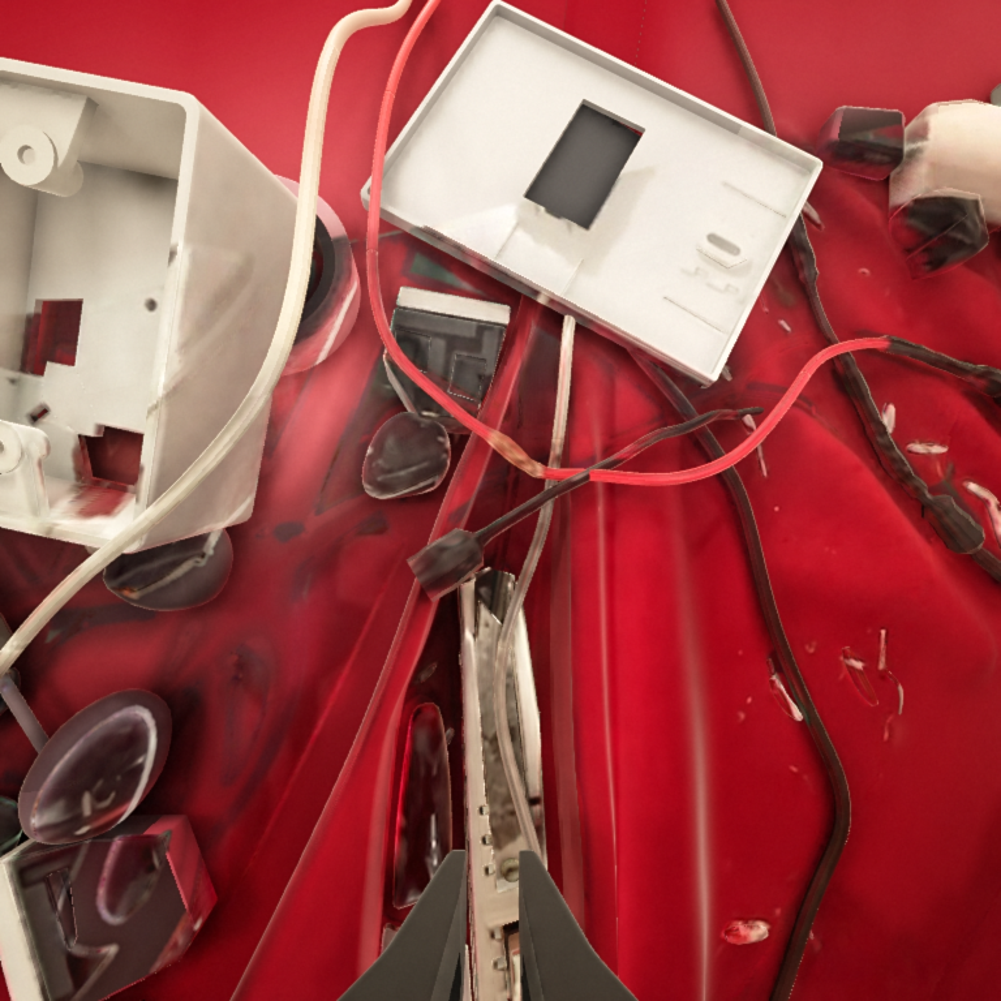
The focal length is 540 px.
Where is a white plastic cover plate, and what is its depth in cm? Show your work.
Pixel: (666, 240)
Edge pixels: (421, 104), (767, 277)
Size in the image = √((767 - 421)² + (277 - 104)²) = 387 px
True size ≈ 12.8 cm
Distance = focal length × true size / size in the image = 540 × 12.8 / 387 = 17.9 cm
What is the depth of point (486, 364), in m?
0.169
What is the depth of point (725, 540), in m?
0.187
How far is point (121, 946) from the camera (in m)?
0.139
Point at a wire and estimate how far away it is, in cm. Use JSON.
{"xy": [842, 830], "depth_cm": 17.5}
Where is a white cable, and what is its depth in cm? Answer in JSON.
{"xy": [170, 497], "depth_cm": 11.3}
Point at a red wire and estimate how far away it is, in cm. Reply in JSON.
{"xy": [394, 78], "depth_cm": 17.9}
